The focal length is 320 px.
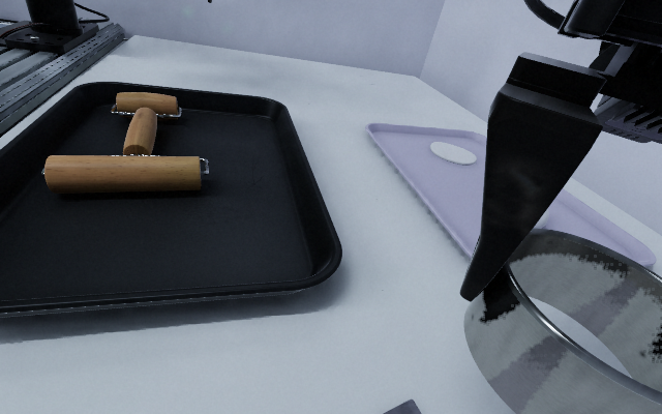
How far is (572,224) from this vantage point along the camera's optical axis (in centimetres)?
36.5

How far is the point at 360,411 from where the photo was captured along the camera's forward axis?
16.5 centimetres

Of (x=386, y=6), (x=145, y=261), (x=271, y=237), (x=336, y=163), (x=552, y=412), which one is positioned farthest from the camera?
(x=386, y=6)

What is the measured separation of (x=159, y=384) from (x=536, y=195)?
17.9 centimetres

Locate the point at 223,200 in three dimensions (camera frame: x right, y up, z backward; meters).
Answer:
(-0.094, 0.006, -0.285)

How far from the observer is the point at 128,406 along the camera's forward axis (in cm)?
14.9

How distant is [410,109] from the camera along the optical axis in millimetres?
634

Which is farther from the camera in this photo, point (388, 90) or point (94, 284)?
point (388, 90)

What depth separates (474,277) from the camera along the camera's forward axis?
0.11 m

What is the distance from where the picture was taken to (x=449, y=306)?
234mm

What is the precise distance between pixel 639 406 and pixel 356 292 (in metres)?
0.16

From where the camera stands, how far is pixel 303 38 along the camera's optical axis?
81.5cm

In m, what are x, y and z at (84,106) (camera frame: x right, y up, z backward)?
(-0.278, 0.113, -0.364)

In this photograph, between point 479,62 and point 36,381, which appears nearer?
point 36,381

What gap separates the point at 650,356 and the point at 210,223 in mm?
258

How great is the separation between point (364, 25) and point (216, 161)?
2.225 feet

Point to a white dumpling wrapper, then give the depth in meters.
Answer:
(450, 153), 0.462 meters

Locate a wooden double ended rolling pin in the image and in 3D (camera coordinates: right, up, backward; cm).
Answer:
(140, 147), at (-16.9, 5.3, -28.8)

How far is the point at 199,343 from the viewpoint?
17.8 cm
